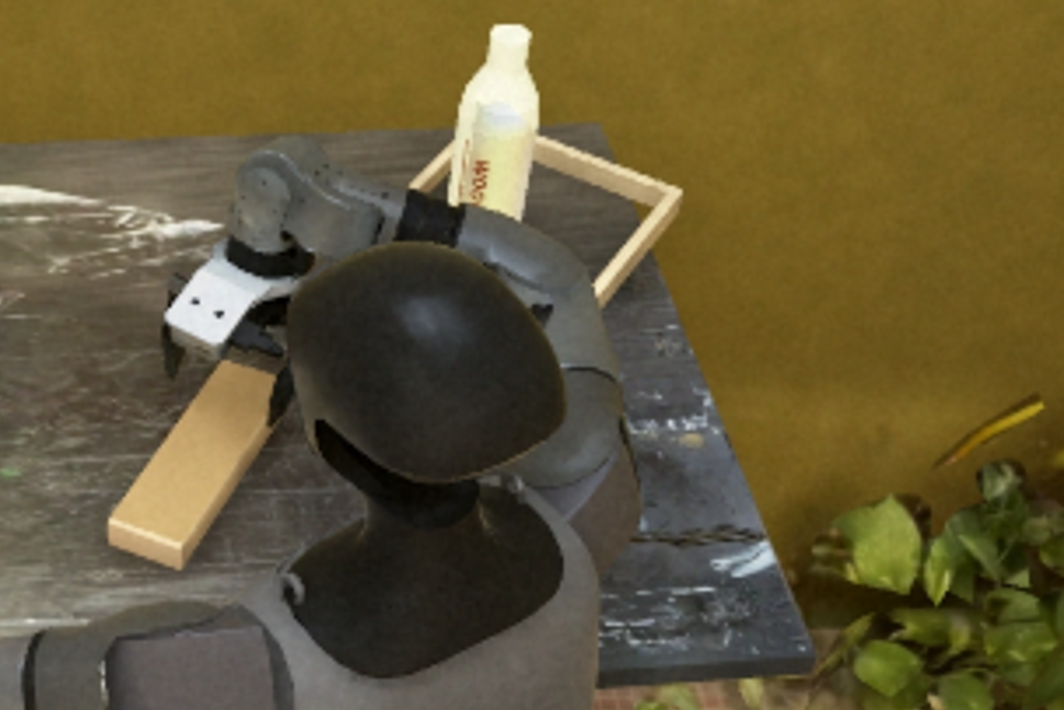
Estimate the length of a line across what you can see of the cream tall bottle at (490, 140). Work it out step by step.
Physical size ≈ 6.3 cm
Endpoints: (455, 135), (533, 146)
Size in the image = √((533 - 455)² + (146 - 135)²) = 79 px
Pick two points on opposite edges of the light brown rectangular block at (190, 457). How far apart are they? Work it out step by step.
Physical size ≈ 6.5 cm
Endpoints: (165, 441), (234, 487)
Size in the image = √((234 - 165)² + (487 - 441)²) = 83 px
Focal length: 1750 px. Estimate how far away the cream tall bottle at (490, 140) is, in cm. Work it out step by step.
Distance from the camera = focal length × physical size / size in the image = 1750 × 6.3 / 79 = 139.6 cm
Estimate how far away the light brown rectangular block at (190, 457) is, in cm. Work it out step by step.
Distance from the camera = focal length × physical size / size in the image = 1750 × 6.5 / 83 = 137.0 cm
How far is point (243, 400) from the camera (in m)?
1.358
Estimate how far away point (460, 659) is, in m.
0.938
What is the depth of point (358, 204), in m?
1.152
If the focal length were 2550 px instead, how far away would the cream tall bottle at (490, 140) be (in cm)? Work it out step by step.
Distance from the camera = focal length × physical size / size in the image = 2550 × 6.3 / 79 = 203.4 cm
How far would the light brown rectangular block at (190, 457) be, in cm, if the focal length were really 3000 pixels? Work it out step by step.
Distance from the camera = focal length × physical size / size in the image = 3000 × 6.5 / 83 = 234.9 cm
